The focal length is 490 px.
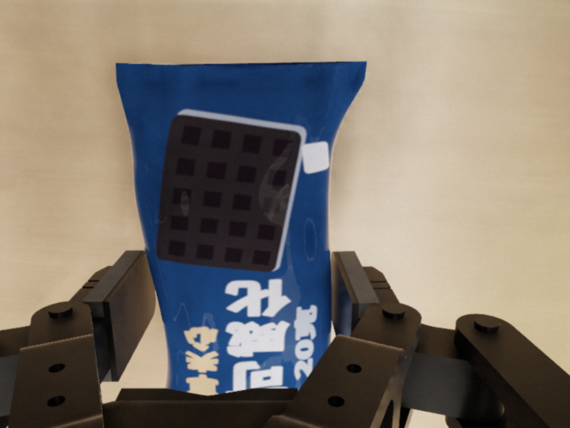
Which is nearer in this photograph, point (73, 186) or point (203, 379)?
point (203, 379)

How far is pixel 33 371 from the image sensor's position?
0.259 feet

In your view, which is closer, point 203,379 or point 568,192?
point 203,379

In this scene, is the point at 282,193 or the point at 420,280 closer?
the point at 282,193

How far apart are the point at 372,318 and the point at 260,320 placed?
4.0 cm

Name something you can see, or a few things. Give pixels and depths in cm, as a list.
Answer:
- blue snack packet [224,312]: 13.5 cm

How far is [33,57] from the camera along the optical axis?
166 millimetres

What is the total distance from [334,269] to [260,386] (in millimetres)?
40

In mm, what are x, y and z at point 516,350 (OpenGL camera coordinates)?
(44, -26, -94)

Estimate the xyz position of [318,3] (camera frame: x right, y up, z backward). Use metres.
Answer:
(0.011, 0.070, -0.161)

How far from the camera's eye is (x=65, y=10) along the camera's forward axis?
0.162 metres

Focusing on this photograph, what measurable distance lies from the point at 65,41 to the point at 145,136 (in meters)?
0.069

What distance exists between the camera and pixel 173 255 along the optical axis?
13.1 centimetres

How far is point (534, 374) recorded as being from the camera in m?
0.086

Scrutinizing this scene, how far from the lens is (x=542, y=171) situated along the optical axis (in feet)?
0.584

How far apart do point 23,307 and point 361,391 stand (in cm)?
16.6

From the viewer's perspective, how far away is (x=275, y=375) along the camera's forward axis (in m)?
0.140

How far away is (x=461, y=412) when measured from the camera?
0.337ft
